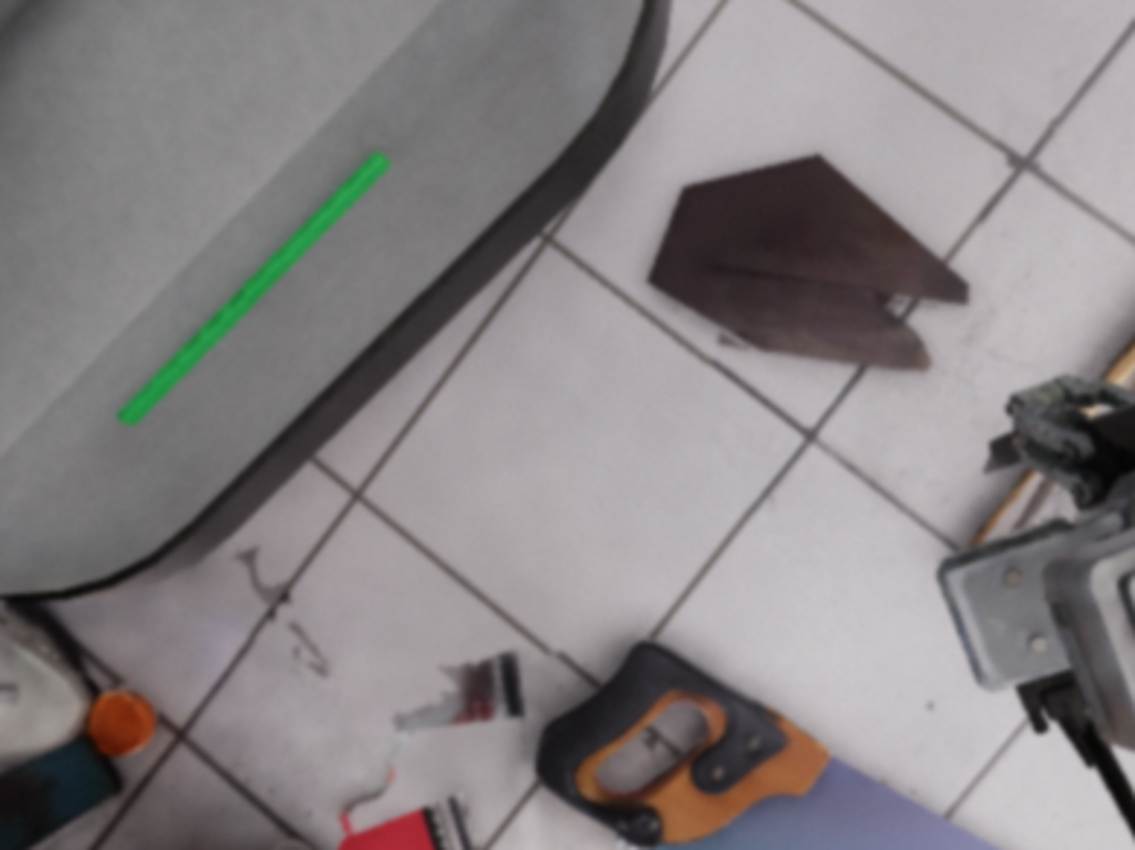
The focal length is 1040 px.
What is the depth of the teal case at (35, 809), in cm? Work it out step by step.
Actual span ≈ 5.4 cm
Edges: (9, 769), (55, 840)
Apparent span = √((55 - 9)² + (840 - 769)²) = 85 px
Distance from the camera = focal length · actual span / apparent span = 1040 · 5.4 / 85 = 66.1 cm
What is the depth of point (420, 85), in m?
0.420
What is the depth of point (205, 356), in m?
0.452
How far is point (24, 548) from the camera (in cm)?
47.3
